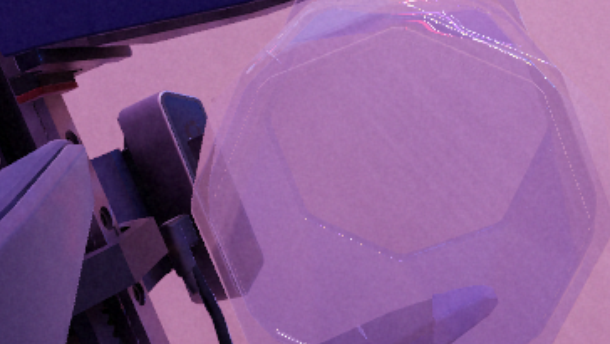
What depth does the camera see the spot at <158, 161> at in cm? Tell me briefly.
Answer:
It's roughly 25.6 cm from the lens.
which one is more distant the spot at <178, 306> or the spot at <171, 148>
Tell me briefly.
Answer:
That would be the spot at <178, 306>.
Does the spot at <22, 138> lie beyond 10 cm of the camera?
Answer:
yes
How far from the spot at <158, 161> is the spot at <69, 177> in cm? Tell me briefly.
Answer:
Looks like 18.6 cm.
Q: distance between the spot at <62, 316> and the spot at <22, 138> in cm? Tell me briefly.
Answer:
~12.1 cm
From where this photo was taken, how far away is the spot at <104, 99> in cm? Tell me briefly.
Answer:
46.3 cm, roughly.
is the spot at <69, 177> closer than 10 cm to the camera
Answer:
yes
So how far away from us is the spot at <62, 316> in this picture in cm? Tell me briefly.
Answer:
Maybe 7.1 cm.
